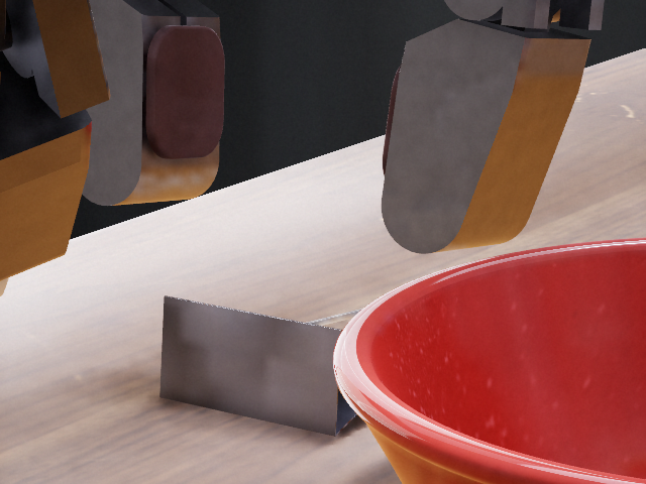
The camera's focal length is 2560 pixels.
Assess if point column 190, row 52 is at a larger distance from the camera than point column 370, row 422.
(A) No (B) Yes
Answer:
B
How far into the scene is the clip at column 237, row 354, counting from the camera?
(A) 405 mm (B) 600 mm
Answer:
B
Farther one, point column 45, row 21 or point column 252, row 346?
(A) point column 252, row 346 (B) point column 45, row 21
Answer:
A
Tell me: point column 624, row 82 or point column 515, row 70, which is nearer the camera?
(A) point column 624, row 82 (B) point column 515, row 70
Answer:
B
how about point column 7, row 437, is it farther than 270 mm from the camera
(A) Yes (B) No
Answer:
A
